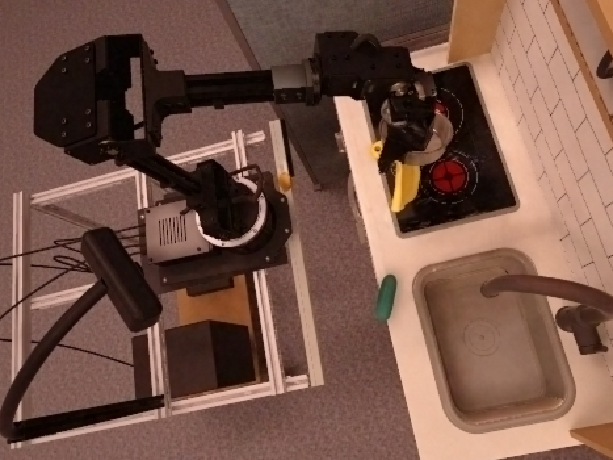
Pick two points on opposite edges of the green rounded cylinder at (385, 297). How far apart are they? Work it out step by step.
Actual size ≈ 7.1 cm
Edge pixels: (381, 320), (391, 273)
Size in pixels = √((391 - 381)² + (320 - 273)²) = 48 px
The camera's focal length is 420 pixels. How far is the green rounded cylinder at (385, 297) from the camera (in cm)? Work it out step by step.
Depth = focal length × actual size / size in pixels = 420 × 7.1 / 48 = 62.1 cm
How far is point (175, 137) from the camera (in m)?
1.556
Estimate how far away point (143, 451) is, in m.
1.291
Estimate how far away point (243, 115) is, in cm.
153.0
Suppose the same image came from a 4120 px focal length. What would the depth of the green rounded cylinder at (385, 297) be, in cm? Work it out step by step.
Depth = focal length × actual size / size in pixels = 4120 × 7.1 / 48 = 609.4 cm
